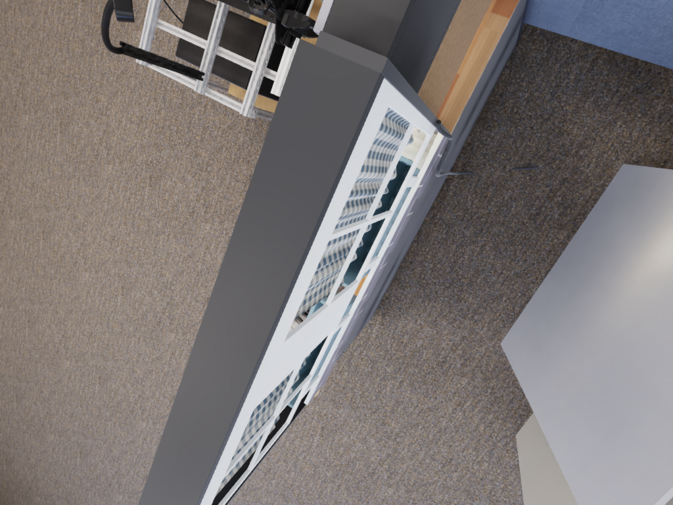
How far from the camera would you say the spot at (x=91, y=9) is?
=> Roughly 166.1 centimeters from the viewpoint.
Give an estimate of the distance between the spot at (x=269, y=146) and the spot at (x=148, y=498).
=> About 44.7 centimeters, straight-line.
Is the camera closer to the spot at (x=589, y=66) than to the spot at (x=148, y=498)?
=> No.
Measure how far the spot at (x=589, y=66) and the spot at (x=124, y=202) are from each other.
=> It's about 188.5 centimeters.
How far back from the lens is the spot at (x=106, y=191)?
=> Depth: 182.8 centimeters.
